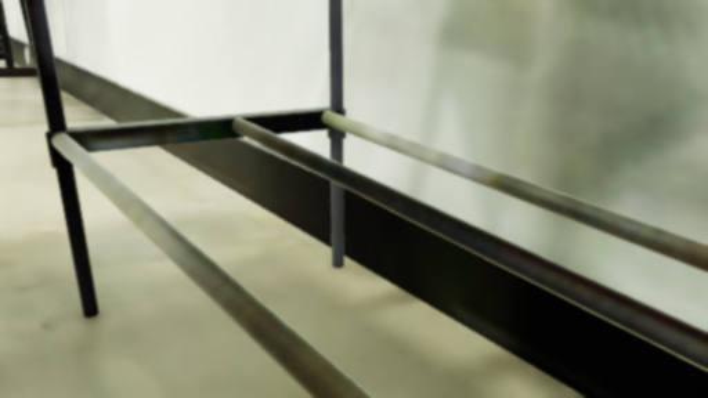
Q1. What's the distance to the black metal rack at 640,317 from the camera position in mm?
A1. 266 mm

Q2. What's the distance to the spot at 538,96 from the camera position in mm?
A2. 529 mm

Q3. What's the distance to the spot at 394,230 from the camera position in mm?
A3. 685 mm

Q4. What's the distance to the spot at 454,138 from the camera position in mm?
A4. 614 mm

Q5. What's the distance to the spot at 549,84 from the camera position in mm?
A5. 519 mm

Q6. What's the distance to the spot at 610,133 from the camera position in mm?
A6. 481 mm

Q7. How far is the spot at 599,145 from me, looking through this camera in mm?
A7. 489 mm

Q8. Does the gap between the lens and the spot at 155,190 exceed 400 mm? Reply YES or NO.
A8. YES

